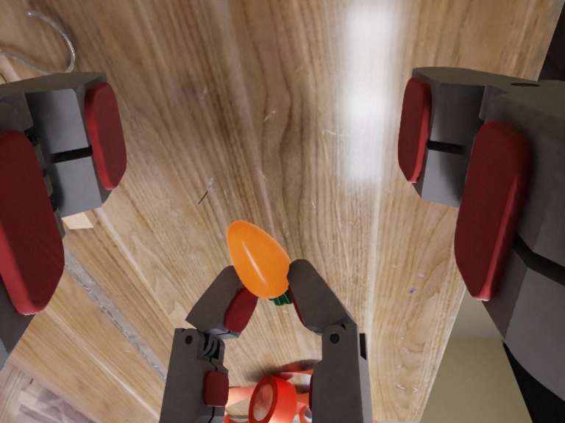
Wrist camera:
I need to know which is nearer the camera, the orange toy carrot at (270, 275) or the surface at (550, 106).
surface at (550, 106)
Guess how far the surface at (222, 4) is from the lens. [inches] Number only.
10.0
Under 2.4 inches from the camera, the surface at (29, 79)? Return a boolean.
False
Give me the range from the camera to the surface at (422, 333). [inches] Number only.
21.1
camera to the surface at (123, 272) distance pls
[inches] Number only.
18.5
